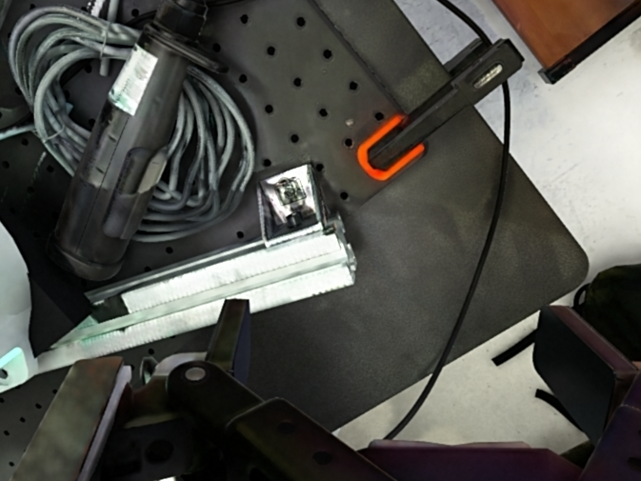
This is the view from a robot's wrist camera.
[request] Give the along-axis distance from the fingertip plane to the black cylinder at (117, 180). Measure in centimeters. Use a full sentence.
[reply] Along the tool axis, the black cylinder sits beyond the tool tip by 16.6 cm.
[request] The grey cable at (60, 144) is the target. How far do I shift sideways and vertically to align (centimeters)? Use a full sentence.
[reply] In the plane normal to the approach direction, the tool must move to align with the grey cable at (60, 144) by 18.6 cm to the left and 2.6 cm up.
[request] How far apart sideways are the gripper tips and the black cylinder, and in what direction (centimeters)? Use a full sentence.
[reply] To be in line with the black cylinder, the fingertips should slide 14.3 cm to the left.
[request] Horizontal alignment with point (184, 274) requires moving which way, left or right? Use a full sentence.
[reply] To bring the tool in line with point (184, 274), nudge it left.
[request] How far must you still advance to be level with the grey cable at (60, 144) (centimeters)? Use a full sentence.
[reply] Along the gripper's pointing direction, the grey cable at (60, 144) lies ahead of the fingertips by 18.8 cm.
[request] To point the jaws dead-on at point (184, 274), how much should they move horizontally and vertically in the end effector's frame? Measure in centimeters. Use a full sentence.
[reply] The alignment correction needed for point (184, 274) in the tool frame is 10.4 cm to the left and 5.6 cm down.
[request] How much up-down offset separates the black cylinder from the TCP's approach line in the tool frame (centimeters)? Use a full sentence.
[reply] On the wrist cam picture, the black cylinder is away from where the fingers aim, vertically, by 0.7 cm up.
